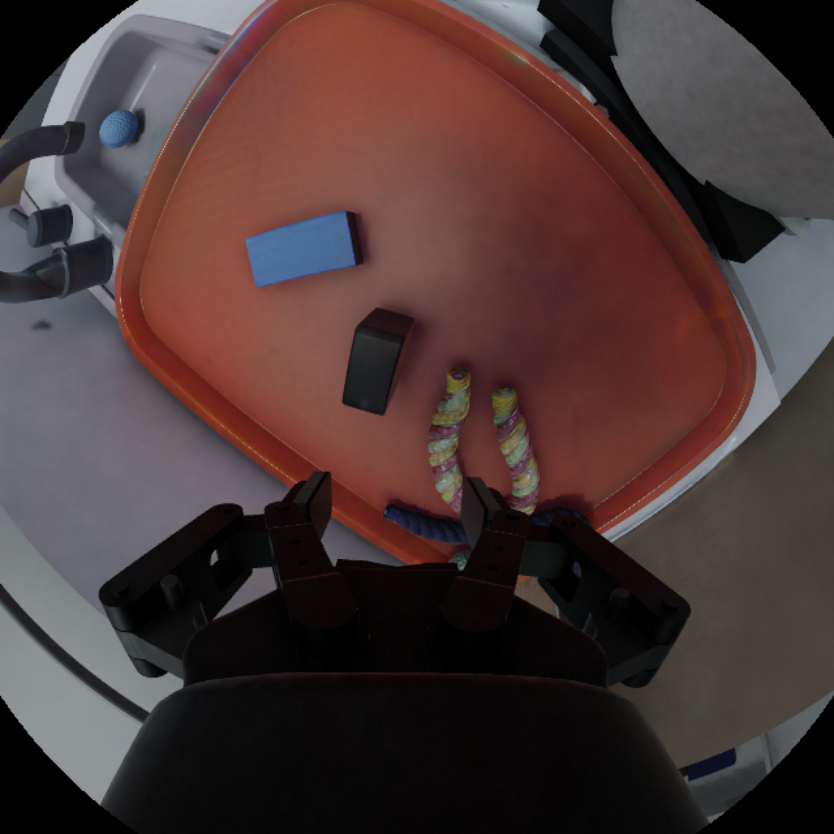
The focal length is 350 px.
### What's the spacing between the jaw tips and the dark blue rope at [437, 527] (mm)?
109 mm

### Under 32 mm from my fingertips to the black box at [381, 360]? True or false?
False

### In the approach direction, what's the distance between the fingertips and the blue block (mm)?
27 mm

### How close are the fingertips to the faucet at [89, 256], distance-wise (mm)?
294 mm

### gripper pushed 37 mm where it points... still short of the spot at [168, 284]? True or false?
True

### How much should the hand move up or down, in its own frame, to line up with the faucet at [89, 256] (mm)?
156 mm up

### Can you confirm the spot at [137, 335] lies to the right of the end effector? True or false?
False

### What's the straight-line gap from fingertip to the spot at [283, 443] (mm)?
129 mm

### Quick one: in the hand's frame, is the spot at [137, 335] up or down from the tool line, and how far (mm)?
87 mm up

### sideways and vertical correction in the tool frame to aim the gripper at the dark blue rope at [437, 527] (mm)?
28 mm right, then 63 mm down

